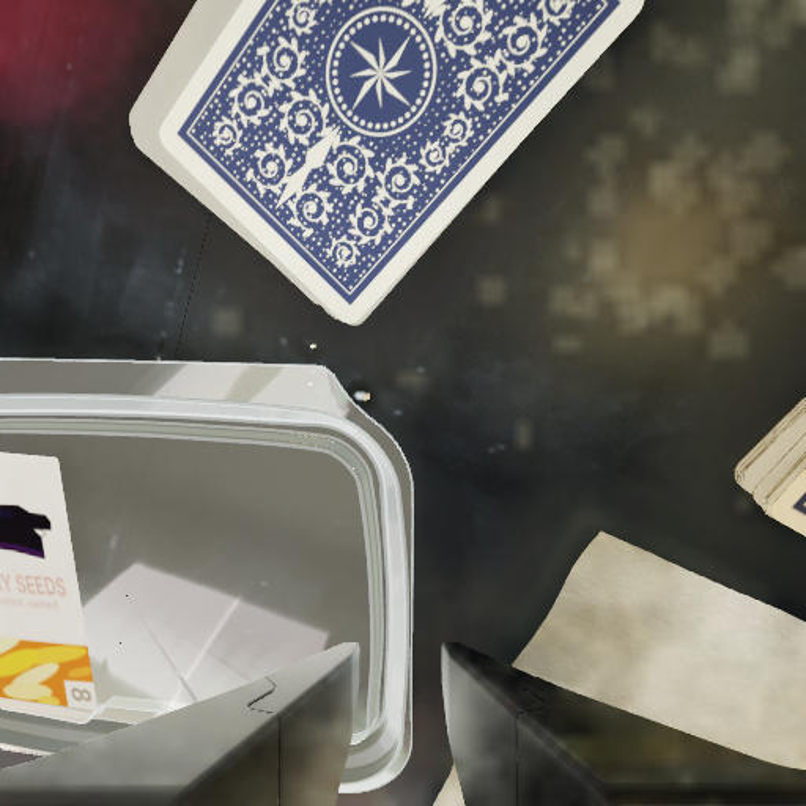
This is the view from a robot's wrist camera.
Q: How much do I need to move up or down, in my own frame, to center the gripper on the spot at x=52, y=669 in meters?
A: Down 0.021 metres
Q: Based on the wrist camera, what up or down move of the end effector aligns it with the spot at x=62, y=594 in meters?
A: Up 0.007 metres
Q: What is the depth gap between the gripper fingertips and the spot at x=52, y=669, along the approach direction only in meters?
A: ~0.028 metres
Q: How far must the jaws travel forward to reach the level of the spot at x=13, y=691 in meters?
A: ~0.033 metres
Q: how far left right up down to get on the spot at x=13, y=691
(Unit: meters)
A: Left 0.130 metres; down 0.030 metres
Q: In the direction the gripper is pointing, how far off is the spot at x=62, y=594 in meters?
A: ~0.020 metres
